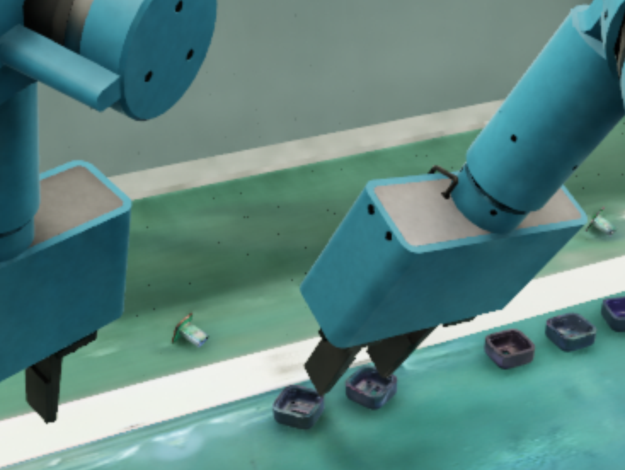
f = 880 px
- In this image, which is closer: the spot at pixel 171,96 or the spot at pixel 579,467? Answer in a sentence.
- It's the spot at pixel 171,96.
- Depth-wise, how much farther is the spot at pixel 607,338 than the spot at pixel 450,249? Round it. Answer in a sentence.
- The spot at pixel 607,338 is 10 in farther back.
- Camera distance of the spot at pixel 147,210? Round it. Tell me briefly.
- Around 36 in.
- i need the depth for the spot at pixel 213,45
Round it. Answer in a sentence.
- The spot at pixel 213,45 sits about 38 in away.
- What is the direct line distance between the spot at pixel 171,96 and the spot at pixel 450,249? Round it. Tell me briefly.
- Best guess: 7 in.
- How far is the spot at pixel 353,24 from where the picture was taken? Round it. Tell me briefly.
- Maybe 40 in.
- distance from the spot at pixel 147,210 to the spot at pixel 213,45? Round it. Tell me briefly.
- Somewhere around 8 in.
